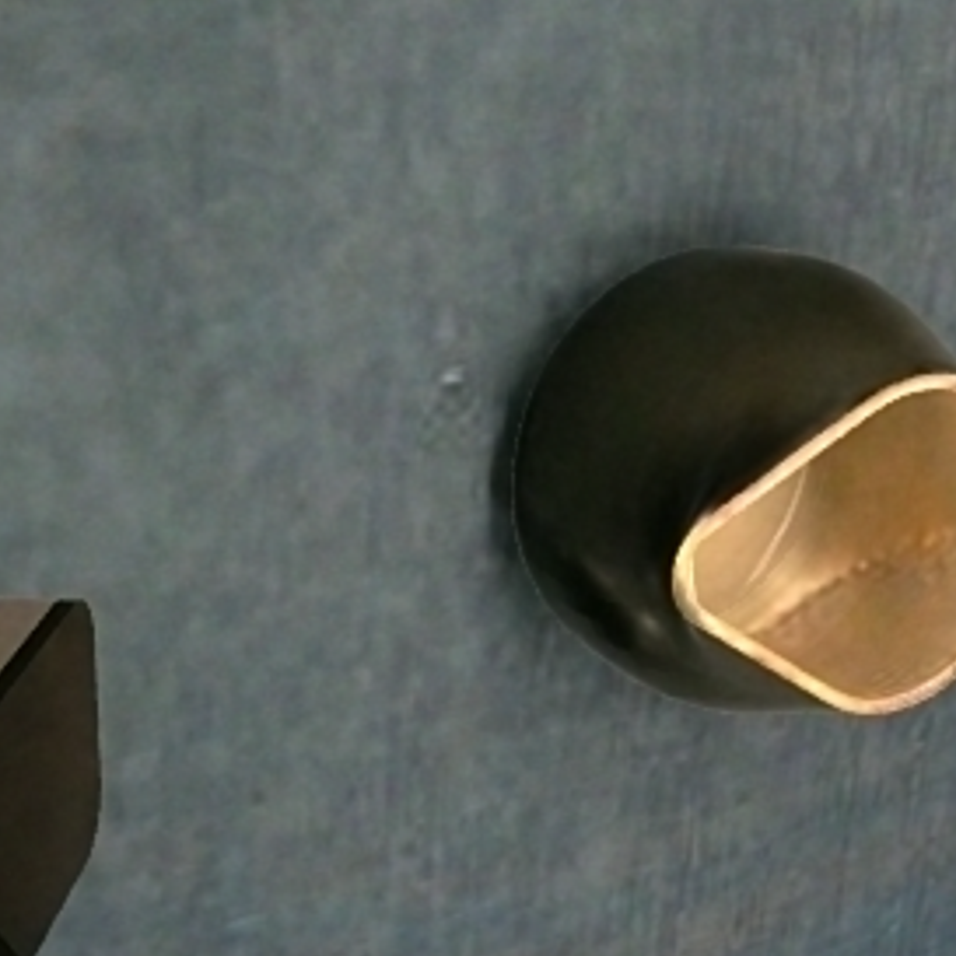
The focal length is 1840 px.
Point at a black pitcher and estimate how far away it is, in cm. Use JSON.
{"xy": [870, 488], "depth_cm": 38.5}
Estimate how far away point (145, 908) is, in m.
0.333
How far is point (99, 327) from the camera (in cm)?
30.6
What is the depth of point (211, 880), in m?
0.339
